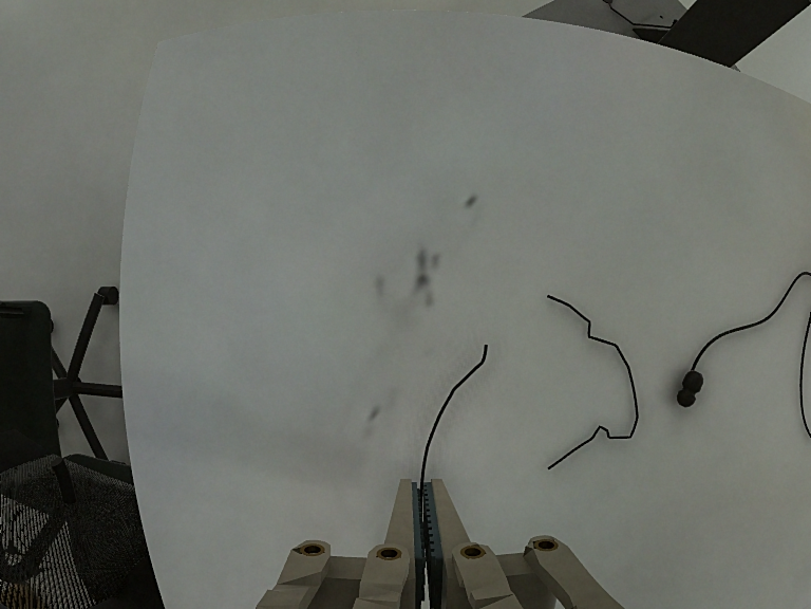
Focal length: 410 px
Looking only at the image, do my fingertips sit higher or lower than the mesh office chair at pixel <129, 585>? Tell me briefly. The fingertips are higher in the image.
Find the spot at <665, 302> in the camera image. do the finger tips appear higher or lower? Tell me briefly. The finger tips are lower in the camera image.
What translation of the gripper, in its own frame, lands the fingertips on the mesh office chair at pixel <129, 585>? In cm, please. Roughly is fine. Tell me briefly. The fingertips need to go 27 centimeters left, 19 centimeters down and 13 centimeters forward.
